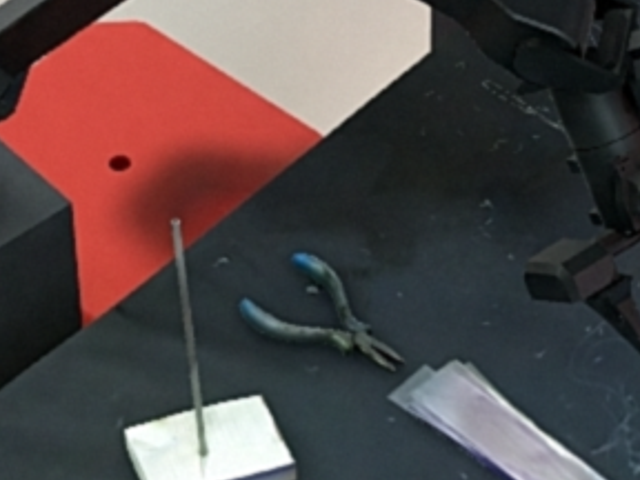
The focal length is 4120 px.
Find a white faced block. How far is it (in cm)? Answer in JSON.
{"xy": [241, 454], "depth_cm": 285.5}
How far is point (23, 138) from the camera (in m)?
3.48
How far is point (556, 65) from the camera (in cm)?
276.3
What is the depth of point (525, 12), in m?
2.75
